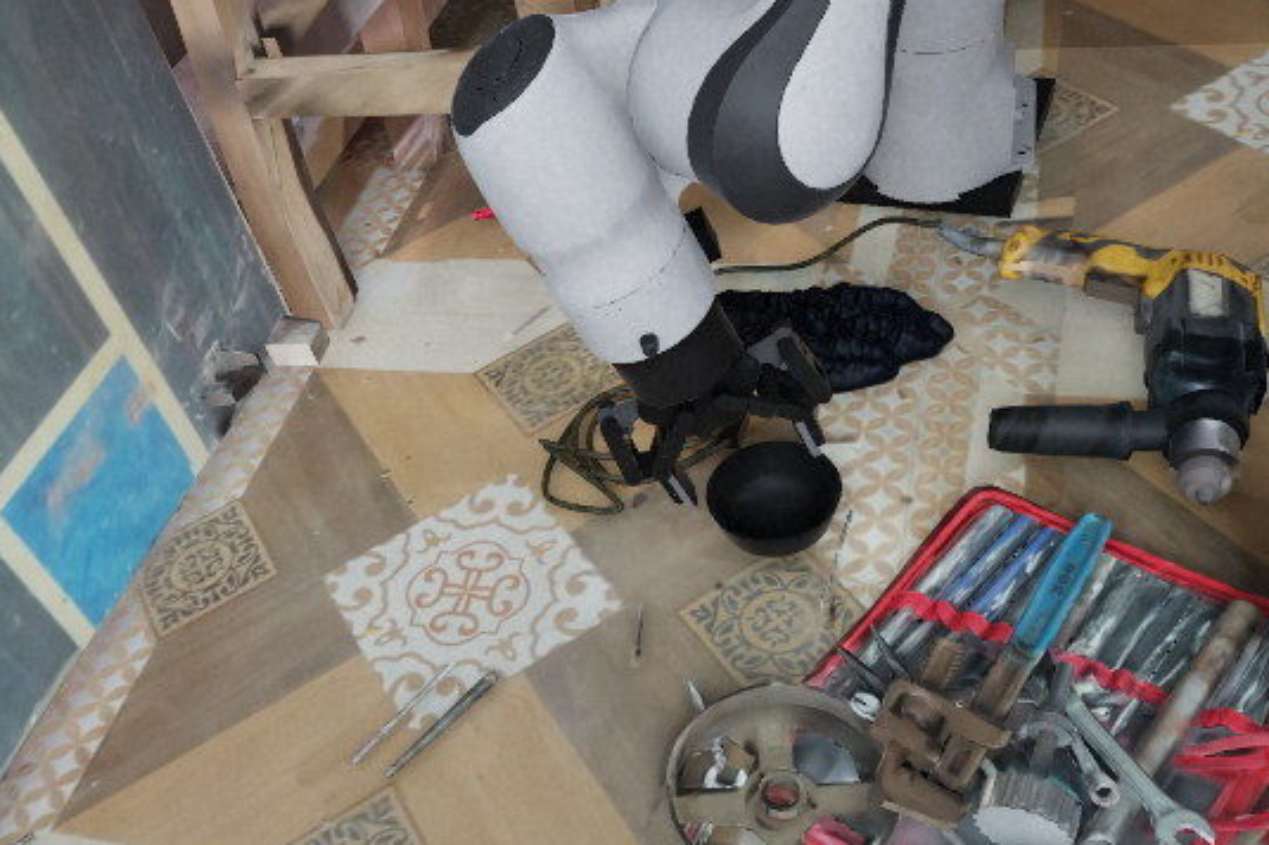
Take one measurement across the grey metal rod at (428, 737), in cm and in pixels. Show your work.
Real size: about 10.9 cm
Opposite edges: (386, 778), (497, 672)
Apparent size = sqrt((497 - 386)^2 + (778 - 672)^2) = 153 px
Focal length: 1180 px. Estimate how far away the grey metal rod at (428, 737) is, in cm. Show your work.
Distance = focal length * real size / apparent size = 1180 * 10.9 / 153 = 84.1 cm
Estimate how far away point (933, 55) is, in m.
1.01
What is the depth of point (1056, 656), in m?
0.78
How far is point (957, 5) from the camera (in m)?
0.98
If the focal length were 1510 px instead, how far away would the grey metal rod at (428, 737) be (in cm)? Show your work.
Distance = focal length * real size / apparent size = 1510 * 10.9 / 153 = 107.6 cm
